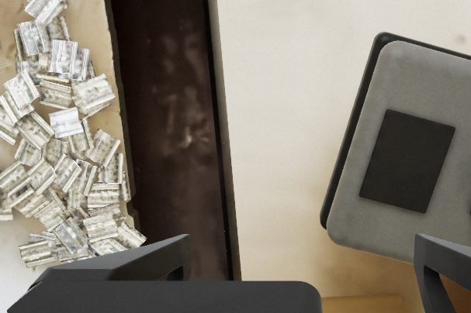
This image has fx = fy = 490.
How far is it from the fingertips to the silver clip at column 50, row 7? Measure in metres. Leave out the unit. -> 0.186
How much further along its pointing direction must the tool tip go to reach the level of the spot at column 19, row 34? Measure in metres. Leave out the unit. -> 0.089
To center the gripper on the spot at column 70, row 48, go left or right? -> left
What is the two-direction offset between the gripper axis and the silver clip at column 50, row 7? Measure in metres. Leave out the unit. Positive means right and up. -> (-0.135, 0.093)
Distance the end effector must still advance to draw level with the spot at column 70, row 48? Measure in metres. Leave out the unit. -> 0.088
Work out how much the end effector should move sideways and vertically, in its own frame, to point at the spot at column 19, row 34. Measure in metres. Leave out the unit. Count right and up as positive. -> (-0.154, 0.078)
